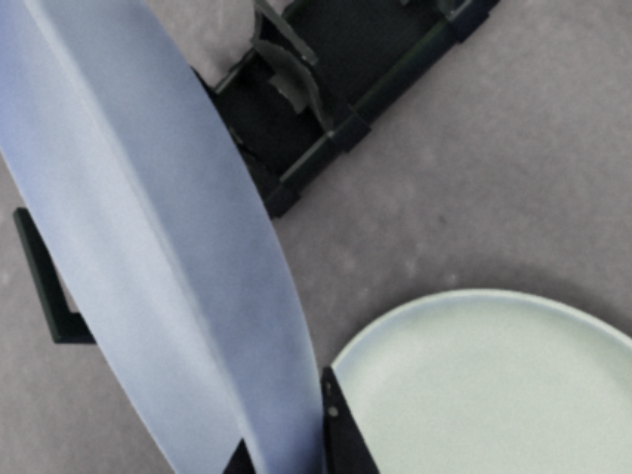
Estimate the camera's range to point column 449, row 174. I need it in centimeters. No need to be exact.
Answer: roughly 28 centimeters
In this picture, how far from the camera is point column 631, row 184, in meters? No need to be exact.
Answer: roughly 0.24 meters
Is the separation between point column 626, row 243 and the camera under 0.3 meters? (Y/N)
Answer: Y
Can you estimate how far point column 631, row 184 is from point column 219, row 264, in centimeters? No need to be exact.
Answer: roughly 25 centimeters
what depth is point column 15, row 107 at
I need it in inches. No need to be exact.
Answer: roughly 7 inches
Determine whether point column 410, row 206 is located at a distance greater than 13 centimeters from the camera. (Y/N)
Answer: Y
